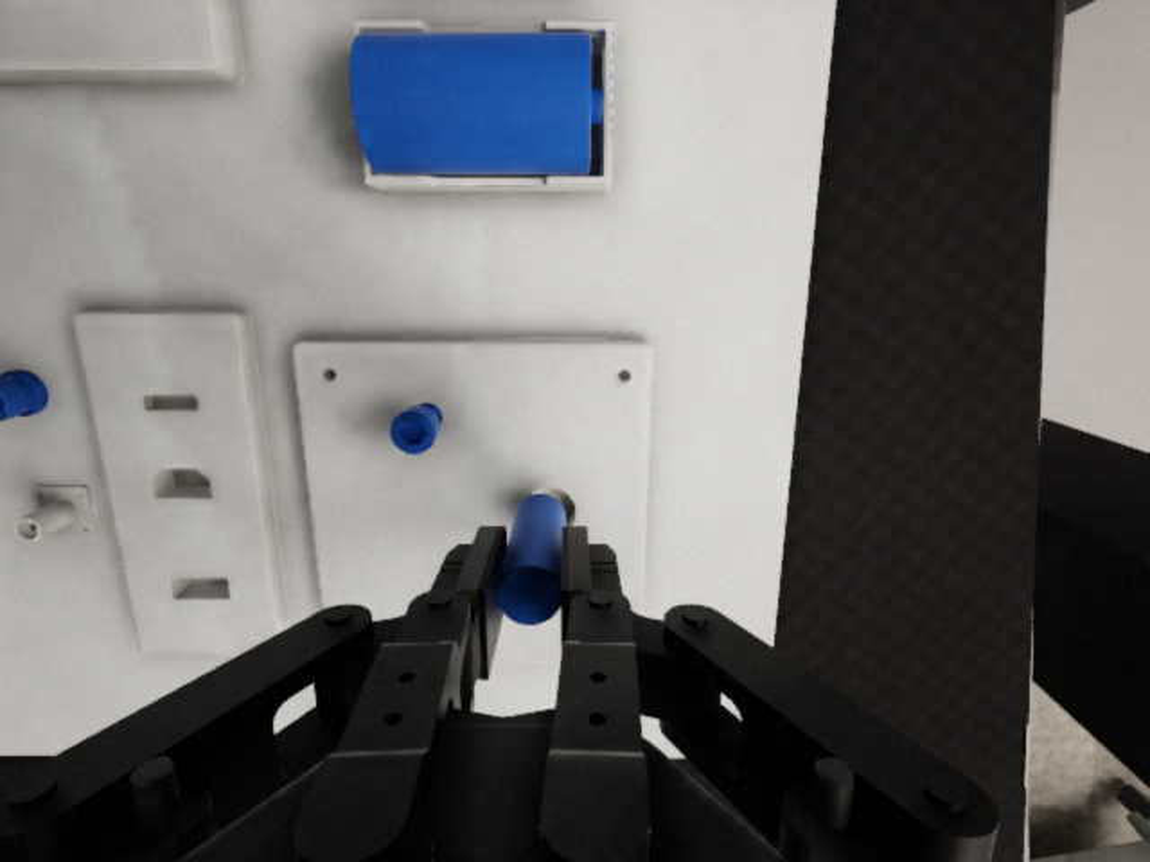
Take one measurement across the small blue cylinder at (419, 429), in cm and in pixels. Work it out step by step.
Real size ≈ 1.3 cm
Edge pixels: (401, 411), (433, 443)
Size in pixels = √((433 - 401)² + (443 - 411)²) = 45 px
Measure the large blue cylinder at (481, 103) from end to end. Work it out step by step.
Real size ≈ 6.2 cm
Edge pixels: (352, 103), (601, 103)
Size in pixels = 601 - 352 = 249 px
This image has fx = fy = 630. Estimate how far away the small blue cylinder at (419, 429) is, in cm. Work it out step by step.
Depth = focal length · real size / size in pixels = 630 · 1.3 / 45 = 18.2 cm
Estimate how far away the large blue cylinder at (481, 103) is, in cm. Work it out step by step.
Depth = focal length · real size / size in pixels = 630 · 6.2 / 249 = 15.7 cm
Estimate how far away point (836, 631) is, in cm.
23.2
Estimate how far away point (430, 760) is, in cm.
8.2
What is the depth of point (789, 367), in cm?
20.0
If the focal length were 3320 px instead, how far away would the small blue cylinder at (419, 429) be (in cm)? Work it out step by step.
Depth = focal length · real size / size in pixels = 3320 · 1.3 / 45 = 95.9 cm
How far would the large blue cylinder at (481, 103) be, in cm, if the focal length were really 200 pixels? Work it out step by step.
Depth = focal length · real size / size in pixels = 200 · 6.2 / 249 = 5.0 cm
